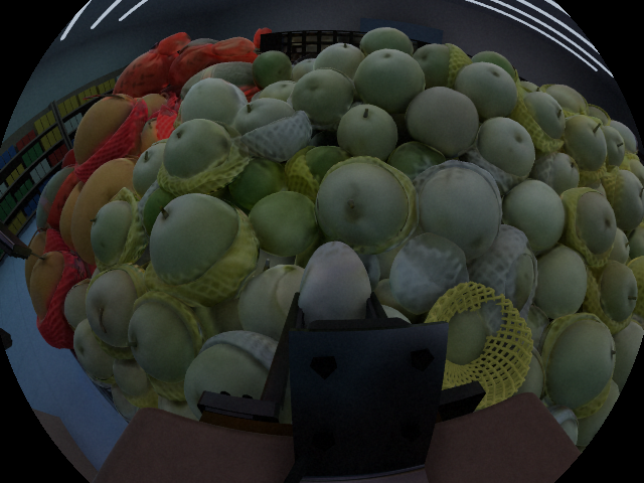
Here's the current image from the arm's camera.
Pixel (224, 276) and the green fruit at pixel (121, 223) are 178 mm apart.
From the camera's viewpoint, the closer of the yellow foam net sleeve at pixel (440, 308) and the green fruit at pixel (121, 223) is the yellow foam net sleeve.
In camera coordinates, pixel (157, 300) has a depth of 168 mm.
